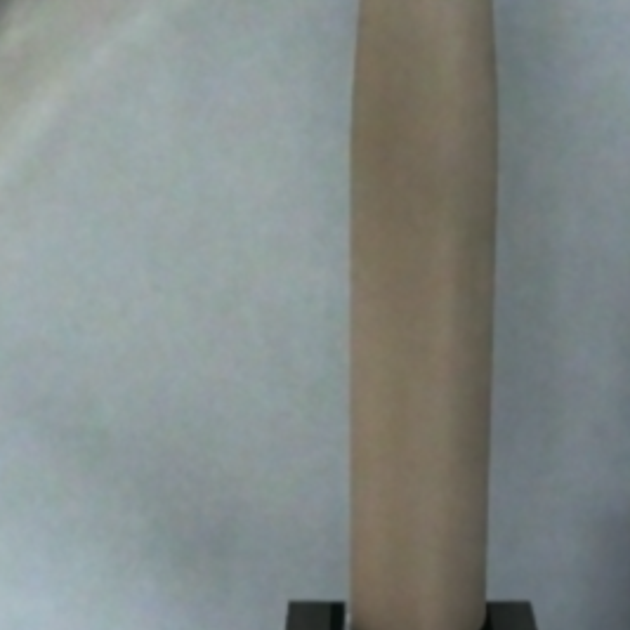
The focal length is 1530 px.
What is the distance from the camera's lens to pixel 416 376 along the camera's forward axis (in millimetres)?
158

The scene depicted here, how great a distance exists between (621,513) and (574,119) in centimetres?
5.7

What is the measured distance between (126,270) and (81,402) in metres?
0.020

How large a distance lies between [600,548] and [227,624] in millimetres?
54

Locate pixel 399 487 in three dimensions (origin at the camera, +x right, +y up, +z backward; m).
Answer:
(0.009, -0.018, -0.163)

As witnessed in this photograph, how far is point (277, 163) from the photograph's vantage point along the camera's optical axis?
7.73 inches

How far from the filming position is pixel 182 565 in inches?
8.48

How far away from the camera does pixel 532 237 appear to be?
0.200m

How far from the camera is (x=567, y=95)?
0.634ft

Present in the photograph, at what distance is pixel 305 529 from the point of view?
0.701ft

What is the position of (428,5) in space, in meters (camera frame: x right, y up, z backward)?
(0.011, 0.030, -0.147)

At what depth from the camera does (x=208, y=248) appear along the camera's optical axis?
200 mm

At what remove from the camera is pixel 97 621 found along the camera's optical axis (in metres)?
0.218

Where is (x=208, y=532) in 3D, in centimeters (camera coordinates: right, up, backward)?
(-1.5, -3.0, -21.4)

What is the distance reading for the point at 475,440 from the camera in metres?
0.163
